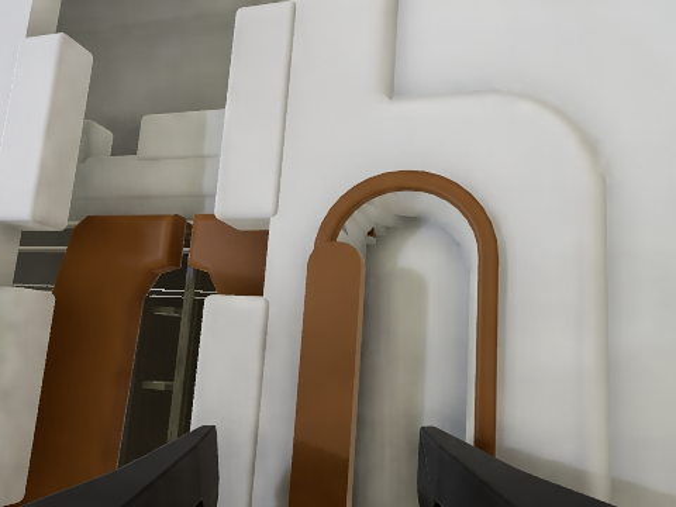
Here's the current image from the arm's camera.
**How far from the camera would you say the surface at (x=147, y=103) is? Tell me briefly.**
Estimated at 231 mm.

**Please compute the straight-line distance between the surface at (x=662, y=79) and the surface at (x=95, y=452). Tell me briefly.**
Estimated: 171 mm.

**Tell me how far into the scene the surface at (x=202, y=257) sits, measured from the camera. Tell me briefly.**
That's 170 mm.

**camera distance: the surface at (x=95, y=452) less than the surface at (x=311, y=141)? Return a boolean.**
False

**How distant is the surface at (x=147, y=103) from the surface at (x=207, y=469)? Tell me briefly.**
172 mm

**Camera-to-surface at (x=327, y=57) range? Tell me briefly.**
It's about 138 mm away.

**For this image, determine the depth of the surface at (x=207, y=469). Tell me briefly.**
Its depth is about 100 mm.

